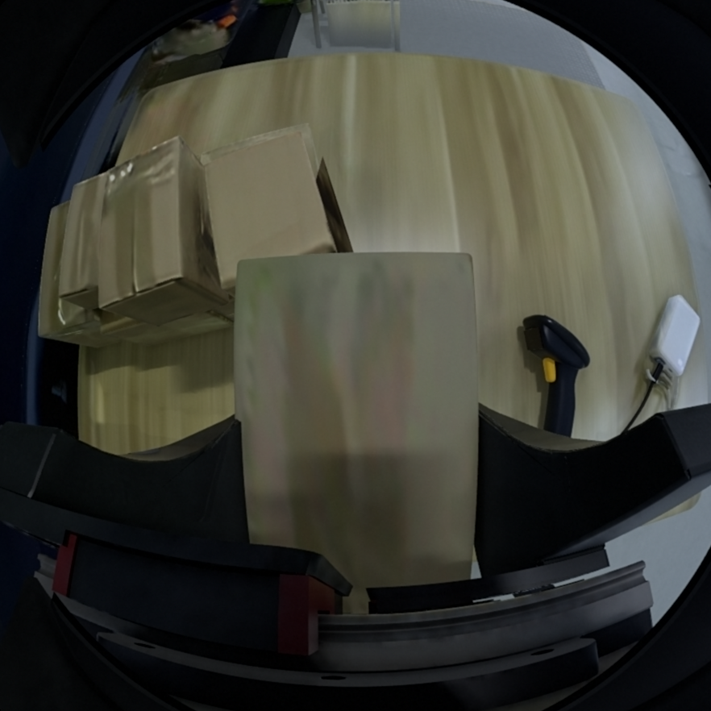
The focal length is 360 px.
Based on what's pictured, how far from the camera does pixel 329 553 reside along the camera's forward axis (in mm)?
107

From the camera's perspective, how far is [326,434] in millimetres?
109

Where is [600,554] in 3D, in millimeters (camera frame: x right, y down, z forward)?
(60, 49, 63)

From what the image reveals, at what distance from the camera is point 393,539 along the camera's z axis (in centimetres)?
10.6

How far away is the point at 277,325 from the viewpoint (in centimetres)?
11.2

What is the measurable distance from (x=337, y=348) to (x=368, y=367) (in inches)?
0.45

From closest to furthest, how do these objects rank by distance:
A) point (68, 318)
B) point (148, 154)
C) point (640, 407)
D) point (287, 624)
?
point (287, 624) < point (148, 154) < point (68, 318) < point (640, 407)

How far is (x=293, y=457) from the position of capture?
11.0 centimetres

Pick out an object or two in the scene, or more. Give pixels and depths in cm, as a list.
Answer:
- white power bank (677, 330): 36.4 cm
- dark barcode scanner (570, 356): 34.4 cm

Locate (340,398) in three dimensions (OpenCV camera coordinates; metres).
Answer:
(-0.005, 0.013, 0.110)

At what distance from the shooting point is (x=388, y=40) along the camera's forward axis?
3.986 ft

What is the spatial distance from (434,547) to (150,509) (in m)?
0.09

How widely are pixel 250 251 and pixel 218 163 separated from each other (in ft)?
0.30

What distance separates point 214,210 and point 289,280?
176mm

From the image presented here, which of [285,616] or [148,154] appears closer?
[285,616]

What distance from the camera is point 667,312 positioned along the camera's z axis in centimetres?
38.0

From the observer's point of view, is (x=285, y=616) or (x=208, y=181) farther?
(x=208, y=181)

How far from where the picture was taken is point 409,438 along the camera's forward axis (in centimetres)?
10.8
